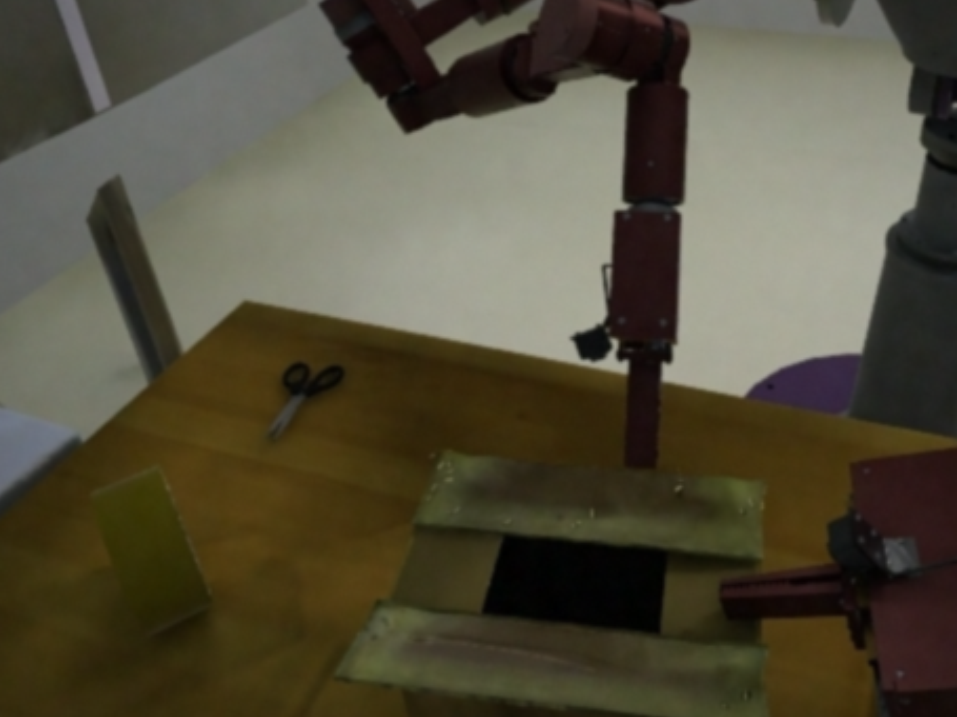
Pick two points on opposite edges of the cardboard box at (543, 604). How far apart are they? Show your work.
Real size ~ 23.5 cm
Opposite edges: (393, 584), (761, 634)
Apparent size = sqrt((761 - 393)**2 + (634 - 584)**2) = 371 px
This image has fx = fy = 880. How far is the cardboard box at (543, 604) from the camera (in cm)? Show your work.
Distance from the camera = focal length * real size / apparent size = 880 * 23.5 / 371 = 55.7 cm
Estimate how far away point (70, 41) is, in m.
0.84
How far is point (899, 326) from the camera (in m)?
1.23
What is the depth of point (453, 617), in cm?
54.7
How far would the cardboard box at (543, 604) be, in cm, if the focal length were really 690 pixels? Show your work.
Distance from the camera = focal length * real size / apparent size = 690 * 23.5 / 371 = 43.7 cm
